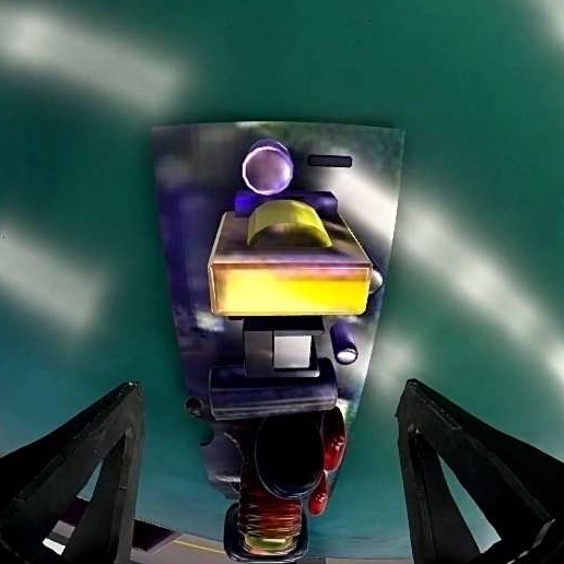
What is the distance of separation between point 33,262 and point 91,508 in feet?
0.257

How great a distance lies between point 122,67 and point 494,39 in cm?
9.9

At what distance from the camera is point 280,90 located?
7.5 cm

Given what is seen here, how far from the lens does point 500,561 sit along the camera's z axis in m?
0.040

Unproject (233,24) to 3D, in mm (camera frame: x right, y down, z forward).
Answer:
(-11, -61, 66)

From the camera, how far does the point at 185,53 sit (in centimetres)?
6.9

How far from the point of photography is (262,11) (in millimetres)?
65

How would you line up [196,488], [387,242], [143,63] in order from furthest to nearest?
[196,488] > [387,242] > [143,63]

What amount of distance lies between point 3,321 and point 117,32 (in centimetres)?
11.1

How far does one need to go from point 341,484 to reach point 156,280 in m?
0.143

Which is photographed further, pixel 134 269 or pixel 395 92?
pixel 134 269

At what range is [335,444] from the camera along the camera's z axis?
0.343 feet

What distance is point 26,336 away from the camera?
0.351 ft

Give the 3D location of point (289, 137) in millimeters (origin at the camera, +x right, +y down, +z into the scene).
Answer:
(2, -34, 77)

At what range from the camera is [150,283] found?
0.099 metres

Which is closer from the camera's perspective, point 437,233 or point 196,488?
point 437,233

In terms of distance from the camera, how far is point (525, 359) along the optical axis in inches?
4.82
